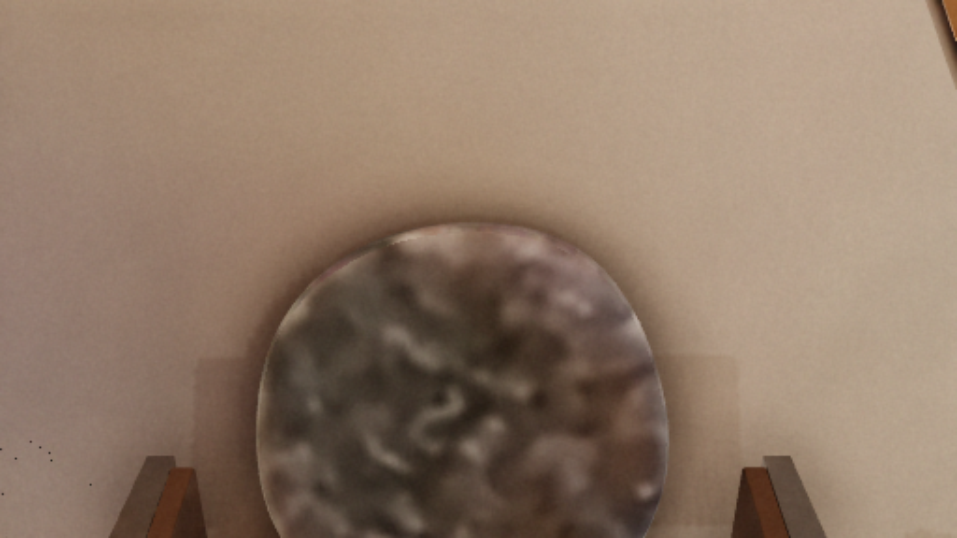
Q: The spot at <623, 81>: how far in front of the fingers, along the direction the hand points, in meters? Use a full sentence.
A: The gripper's remaining advance to be level with the spot at <623, 81> is 0.040 m.
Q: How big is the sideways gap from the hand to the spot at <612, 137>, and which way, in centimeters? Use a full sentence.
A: The lateral offset of the spot at <612, 137> from the gripper fingertips is 2.1 cm right.
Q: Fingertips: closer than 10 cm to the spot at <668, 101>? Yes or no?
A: Yes.
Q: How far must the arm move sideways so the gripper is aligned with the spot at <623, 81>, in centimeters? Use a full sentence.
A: The left/right gap between the gripper fingers and the spot at <623, 81> measures 2.3 cm right.
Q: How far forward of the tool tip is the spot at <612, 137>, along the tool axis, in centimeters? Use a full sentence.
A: Looking down the gripper's axis, the fingertips are behind the spot at <612, 137> by 3.7 cm.
